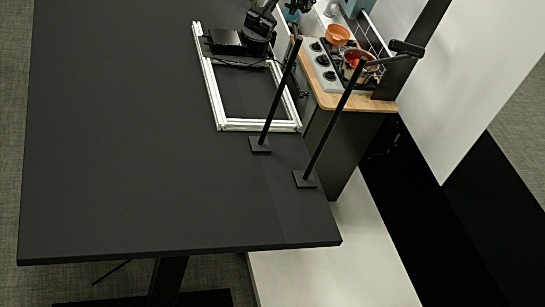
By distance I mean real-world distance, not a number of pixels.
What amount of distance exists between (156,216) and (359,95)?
2.786ft

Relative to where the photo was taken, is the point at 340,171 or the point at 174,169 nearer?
the point at 174,169

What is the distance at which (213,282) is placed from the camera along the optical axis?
6.008ft

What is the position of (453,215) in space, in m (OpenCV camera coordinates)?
(0.617, 0.212, 1.814)

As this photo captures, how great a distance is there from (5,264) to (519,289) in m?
1.606

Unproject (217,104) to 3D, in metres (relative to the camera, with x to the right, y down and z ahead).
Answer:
(-0.161, -0.144, 1.566)

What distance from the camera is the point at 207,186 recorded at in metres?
1.363

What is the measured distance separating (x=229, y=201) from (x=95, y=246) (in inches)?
13.58

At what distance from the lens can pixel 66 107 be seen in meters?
1.413

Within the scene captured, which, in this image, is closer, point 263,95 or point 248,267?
point 263,95

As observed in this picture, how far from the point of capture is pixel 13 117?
6.832 ft

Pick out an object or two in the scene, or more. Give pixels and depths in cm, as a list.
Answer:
- orange pot [332, 34]: 194.2 cm

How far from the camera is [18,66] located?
228.3 cm

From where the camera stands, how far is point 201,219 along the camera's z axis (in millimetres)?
1286

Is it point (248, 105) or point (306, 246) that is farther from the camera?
point (248, 105)

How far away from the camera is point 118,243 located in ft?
3.867

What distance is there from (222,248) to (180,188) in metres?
0.196

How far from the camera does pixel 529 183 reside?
8.999 feet
